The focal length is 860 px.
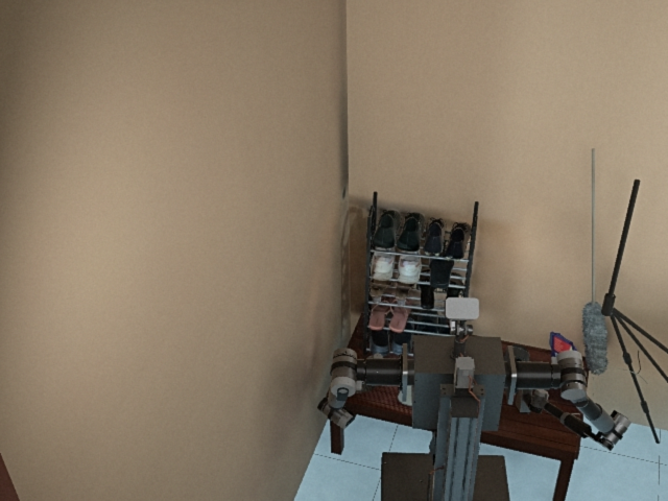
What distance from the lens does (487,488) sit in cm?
340.7

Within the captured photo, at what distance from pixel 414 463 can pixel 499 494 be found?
355 millimetres

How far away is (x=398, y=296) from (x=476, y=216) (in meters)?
0.487

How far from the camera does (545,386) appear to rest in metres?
2.919

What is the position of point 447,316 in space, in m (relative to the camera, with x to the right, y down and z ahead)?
(0.370, 0.217, 2.814)

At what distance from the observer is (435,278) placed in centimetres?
363.0

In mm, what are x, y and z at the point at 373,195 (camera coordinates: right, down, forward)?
(165, -231, 3634)

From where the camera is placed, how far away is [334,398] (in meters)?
3.183

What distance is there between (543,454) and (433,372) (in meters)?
1.015

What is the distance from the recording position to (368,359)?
2.970 m

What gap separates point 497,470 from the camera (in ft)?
11.408

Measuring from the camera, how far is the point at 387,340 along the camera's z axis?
153.68 inches

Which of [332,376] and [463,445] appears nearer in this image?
[463,445]

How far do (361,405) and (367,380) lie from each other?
83.0 cm

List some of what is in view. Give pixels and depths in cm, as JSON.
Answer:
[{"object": "metal shoe rack", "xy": [372, 230], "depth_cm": 367.8}, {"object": "dark shoe", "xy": [431, 235], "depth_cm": 359.1}, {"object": "white sneaker", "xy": [411, 272], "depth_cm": 360.2}]

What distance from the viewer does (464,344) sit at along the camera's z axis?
286.7 cm

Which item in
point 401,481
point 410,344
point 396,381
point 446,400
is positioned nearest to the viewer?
point 446,400

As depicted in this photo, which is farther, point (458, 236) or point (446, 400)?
point (458, 236)
